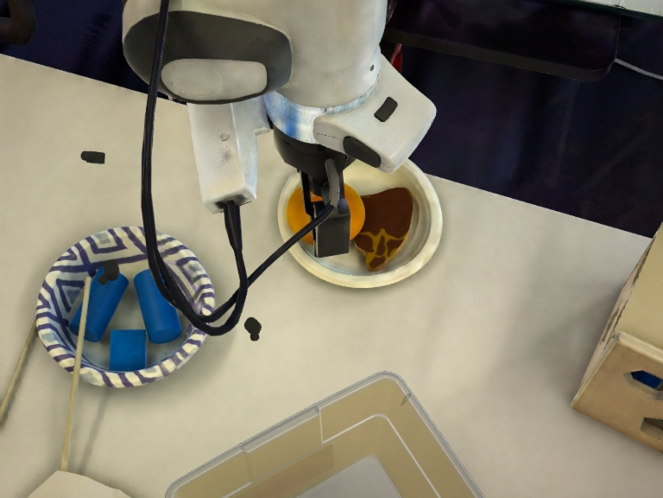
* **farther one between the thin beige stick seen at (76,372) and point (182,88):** the thin beige stick seen at (76,372)
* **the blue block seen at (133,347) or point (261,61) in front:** point (261,61)
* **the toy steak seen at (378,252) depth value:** 94.9cm
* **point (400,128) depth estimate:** 76.1cm
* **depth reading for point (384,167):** 76.3cm
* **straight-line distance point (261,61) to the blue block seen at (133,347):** 32.1cm
